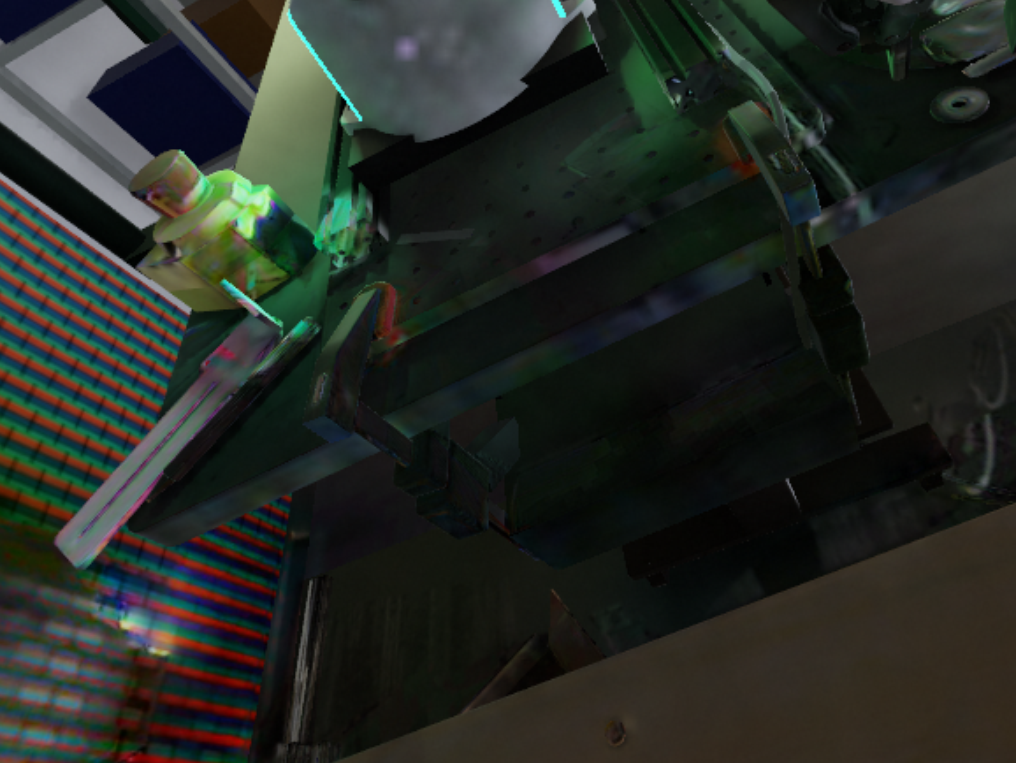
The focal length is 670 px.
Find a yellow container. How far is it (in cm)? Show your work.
Pixel: (271, 238)
Edges: (168, 293), (249, 181)
Apparent size = sqrt((249 - 168)**2 + (293 - 181)**2) = 138 px
Real size ~ 10.1 cm
Distance from the camera = focal length * real size / apparent size = 670 * 10.1 / 138 = 49.0 cm
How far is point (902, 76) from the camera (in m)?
0.296
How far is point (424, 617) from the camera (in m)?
1.276
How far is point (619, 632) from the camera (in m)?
1.116
